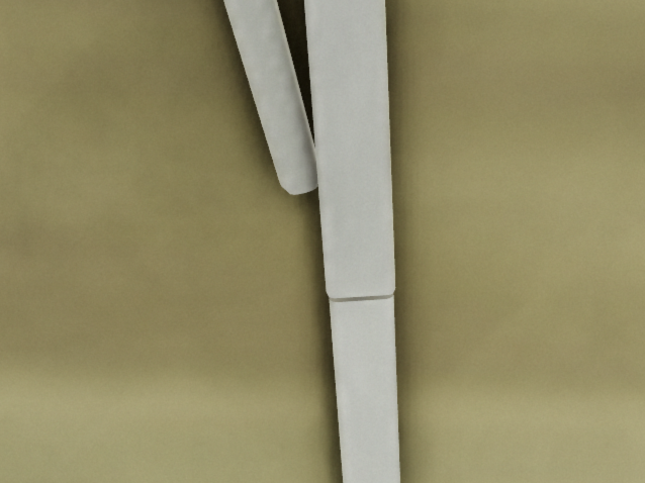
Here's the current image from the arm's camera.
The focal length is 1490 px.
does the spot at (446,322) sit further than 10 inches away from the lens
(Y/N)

N

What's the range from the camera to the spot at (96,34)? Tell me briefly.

The camera sees the spot at (96,34) at a depth of 5.1 inches.

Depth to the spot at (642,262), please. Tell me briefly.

Along the camera's viewing axis, the spot at (642,262) is 5.4 inches out.

